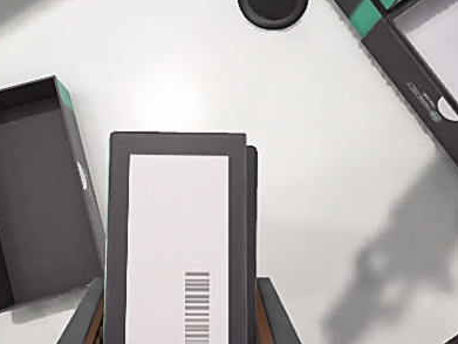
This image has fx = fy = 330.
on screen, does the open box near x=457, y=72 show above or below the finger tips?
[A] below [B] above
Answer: B
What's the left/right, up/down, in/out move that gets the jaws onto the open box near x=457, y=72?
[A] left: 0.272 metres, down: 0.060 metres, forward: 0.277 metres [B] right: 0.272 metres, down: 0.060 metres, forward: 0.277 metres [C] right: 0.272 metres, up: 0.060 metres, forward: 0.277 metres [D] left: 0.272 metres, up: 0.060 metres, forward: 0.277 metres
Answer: C
